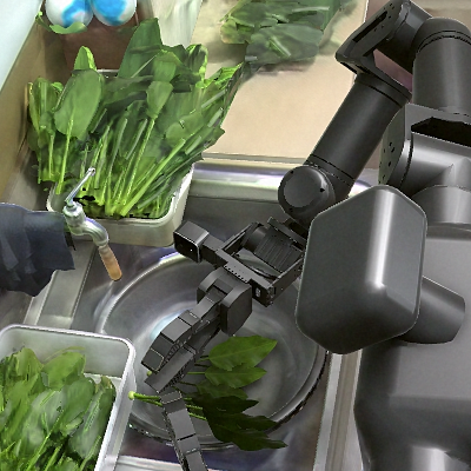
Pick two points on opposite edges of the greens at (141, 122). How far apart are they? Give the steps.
Actual span: about 23.5 cm
Endpoints: (71, 75), (198, 161)
Span in the image = sqrt((198 - 71)^2 + (161 - 75)^2) = 153 px
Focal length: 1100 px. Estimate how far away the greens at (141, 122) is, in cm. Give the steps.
Distance from the camera = focal length * actual span / span in the image = 1100 * 23.5 / 153 = 169.0 cm
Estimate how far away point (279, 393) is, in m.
1.829
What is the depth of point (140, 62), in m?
1.730
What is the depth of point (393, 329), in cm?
99.7
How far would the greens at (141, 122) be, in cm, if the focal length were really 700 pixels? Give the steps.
Distance from the camera = focal length * actual span / span in the image = 700 * 23.5 / 153 = 107.5 cm
